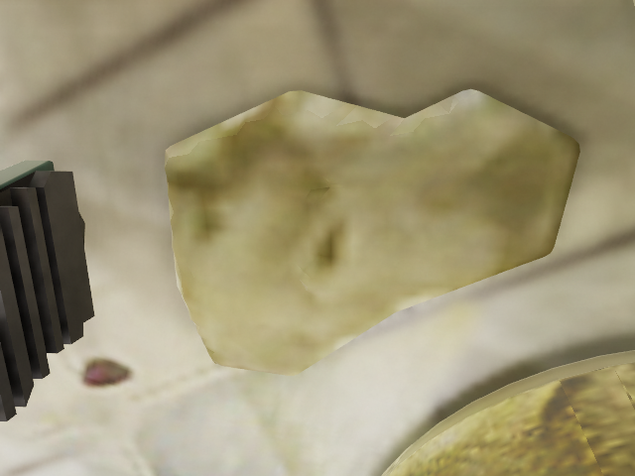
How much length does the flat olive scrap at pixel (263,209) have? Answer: Somewhere around 67 mm.
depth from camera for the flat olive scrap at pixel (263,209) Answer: It's about 94 mm away.
